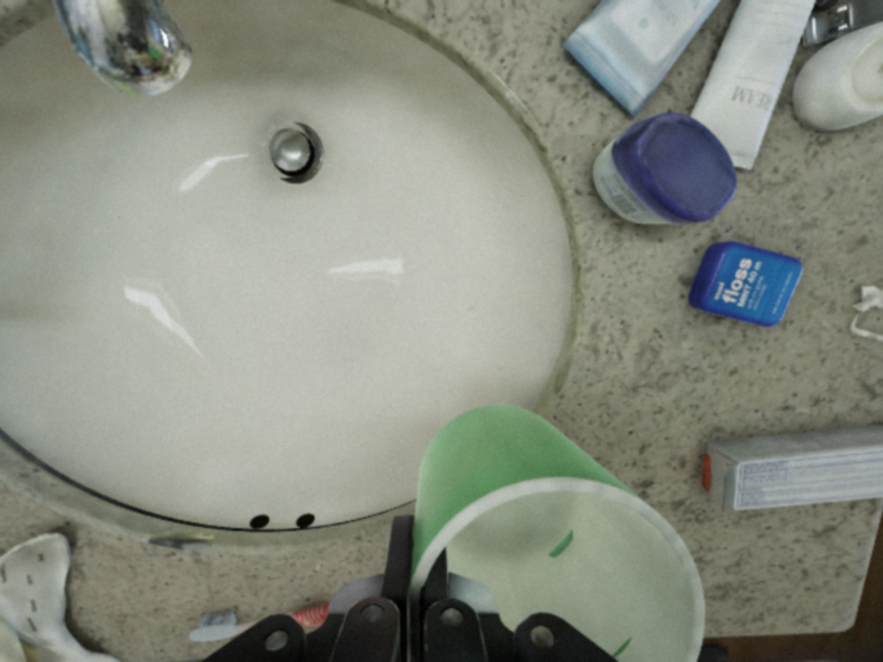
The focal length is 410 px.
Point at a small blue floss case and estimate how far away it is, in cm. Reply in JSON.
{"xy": [734, 284], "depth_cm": 23.3}
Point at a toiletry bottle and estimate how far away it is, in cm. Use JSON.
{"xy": [657, 186], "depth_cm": 18.2}
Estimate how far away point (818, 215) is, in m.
0.242
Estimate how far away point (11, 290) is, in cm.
30.8
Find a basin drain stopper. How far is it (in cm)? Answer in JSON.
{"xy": [290, 152], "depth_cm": 35.6}
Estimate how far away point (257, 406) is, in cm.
37.6
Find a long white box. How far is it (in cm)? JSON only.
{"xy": [725, 477], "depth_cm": 24.6}
